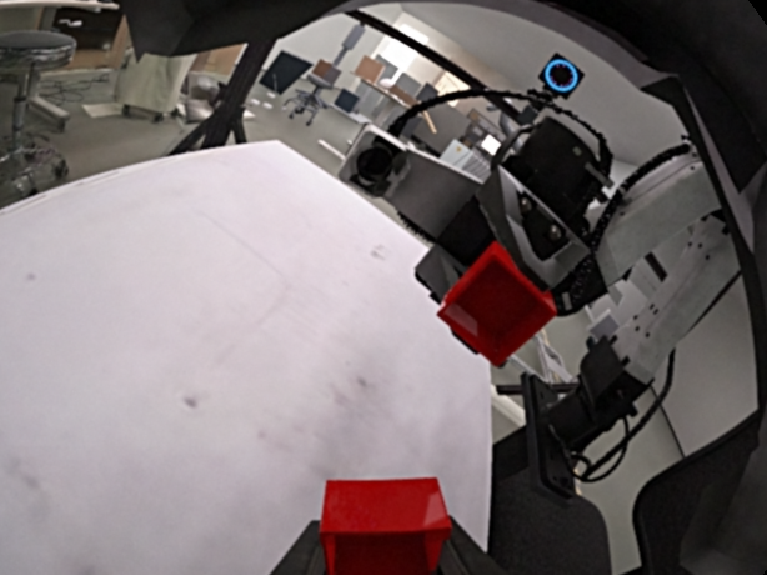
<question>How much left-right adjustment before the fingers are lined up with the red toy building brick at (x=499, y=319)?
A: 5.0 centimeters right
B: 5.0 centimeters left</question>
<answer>A</answer>
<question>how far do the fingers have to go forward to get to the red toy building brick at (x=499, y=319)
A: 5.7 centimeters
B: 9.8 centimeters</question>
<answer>A</answer>
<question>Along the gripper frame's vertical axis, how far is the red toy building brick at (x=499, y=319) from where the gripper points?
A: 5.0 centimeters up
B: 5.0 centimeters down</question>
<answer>A</answer>
